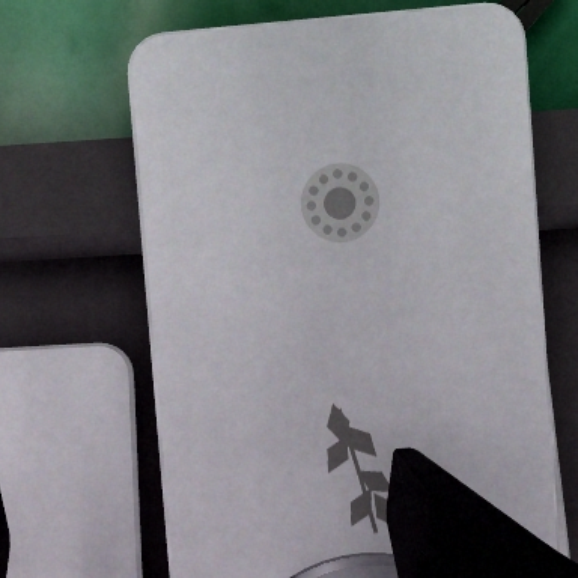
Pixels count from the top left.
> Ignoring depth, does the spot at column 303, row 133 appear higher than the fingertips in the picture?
Yes
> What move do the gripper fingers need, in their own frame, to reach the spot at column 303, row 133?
Right: 0.8 in; up: 1.6 in; forward: 1.9 in
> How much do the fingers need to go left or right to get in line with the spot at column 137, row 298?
Left: 0.4 in
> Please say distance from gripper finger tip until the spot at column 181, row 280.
1.6 in
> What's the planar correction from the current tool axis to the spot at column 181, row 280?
Left: 0.1 in; up: 0.7 in
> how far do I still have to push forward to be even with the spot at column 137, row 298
2.2 in
